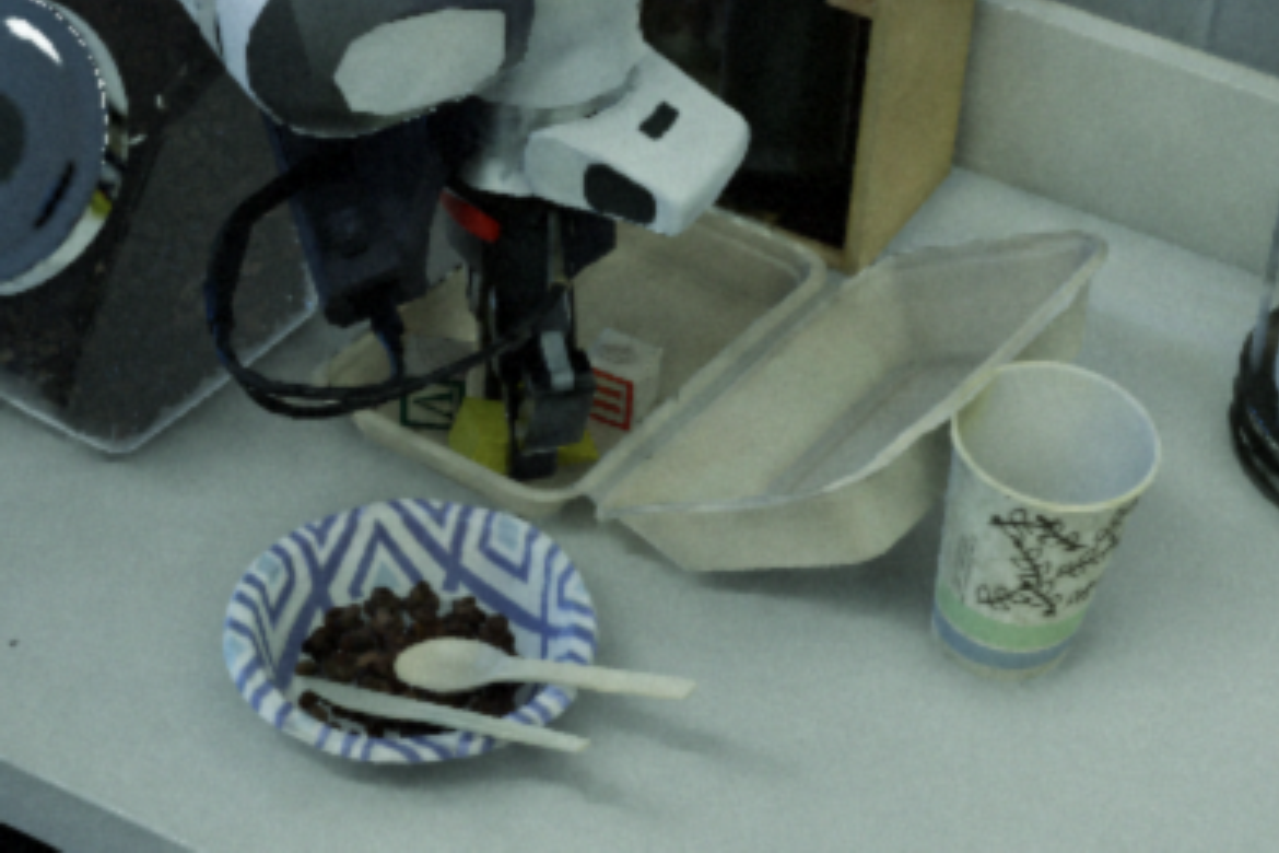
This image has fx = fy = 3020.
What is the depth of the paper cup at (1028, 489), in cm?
129.2
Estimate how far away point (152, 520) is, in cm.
131.6
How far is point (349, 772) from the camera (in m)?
1.212
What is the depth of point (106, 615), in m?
1.268
